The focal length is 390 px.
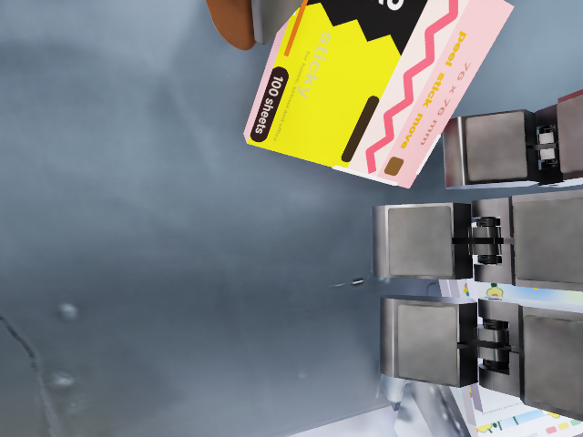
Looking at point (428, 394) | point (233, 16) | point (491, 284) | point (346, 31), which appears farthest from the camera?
point (428, 394)

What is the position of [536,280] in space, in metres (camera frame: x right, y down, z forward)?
(0.079, 0.020, 0.126)

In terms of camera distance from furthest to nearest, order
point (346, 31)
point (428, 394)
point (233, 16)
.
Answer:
point (428, 394)
point (346, 31)
point (233, 16)

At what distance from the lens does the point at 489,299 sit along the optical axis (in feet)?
0.474

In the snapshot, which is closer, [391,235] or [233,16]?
[233,16]

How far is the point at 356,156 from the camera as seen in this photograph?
161mm

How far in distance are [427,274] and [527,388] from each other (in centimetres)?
4.6

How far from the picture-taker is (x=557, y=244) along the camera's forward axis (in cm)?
12.1

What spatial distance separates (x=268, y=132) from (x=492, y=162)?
3.52 inches

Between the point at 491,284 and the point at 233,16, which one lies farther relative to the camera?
the point at 491,284

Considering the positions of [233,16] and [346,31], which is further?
[346,31]

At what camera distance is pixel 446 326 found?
0.135 metres

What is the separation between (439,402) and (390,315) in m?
0.158

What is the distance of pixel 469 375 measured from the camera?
5.40 inches

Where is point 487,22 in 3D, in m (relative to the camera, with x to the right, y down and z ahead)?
(0.072, -0.072, 0.143)

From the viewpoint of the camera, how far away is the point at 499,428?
23.6cm

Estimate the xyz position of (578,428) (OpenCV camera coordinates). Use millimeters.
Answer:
(178, 130, 240)

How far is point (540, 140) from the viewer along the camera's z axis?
15.7cm

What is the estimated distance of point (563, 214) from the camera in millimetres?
120

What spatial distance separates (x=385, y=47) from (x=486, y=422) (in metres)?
0.220

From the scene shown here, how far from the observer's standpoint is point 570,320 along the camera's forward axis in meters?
0.114

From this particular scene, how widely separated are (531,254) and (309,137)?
0.285ft

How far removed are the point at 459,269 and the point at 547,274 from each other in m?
0.029
